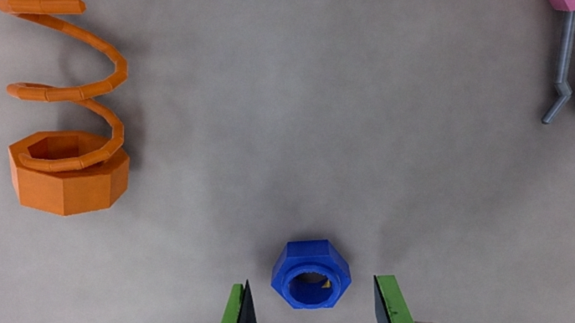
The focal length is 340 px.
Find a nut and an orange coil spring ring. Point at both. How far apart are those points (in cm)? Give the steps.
Nut: at (295, 254), depth ≈ 15.6 cm
Orange coil spring ring: at (91, 171), depth ≈ 12.2 cm
Gap across the image ≈ 8.4 cm
Depth gap = 15.6 - 12.2 = 3.4 cm
Straight-line distance = sqrt(gap across the image^2 + depth gap^2) = sqrt(8.4^2 + 3.4^2) = 9.1 cm
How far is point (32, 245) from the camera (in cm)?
17.9
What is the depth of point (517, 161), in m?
0.14
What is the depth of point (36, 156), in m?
0.13
